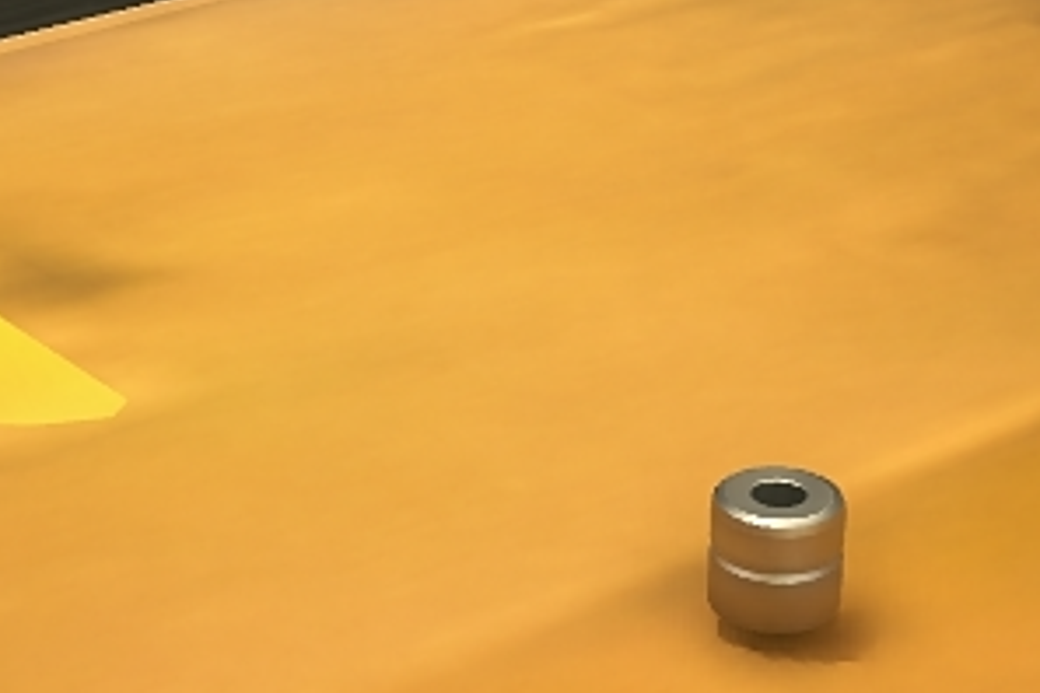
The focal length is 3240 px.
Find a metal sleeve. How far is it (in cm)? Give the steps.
Location: (782, 565)
Endpoints: (771, 633), (781, 465)
Size in pixels = √((781 - 771)² + (633 - 465)²) = 168 px
Physical size ≈ 1.4 cm
Depth = focal length · physical size / size in pixels = 3240 · 1.4 / 168 = 27.0 cm
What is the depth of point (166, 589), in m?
0.272
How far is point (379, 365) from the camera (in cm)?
31.2
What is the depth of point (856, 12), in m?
0.404
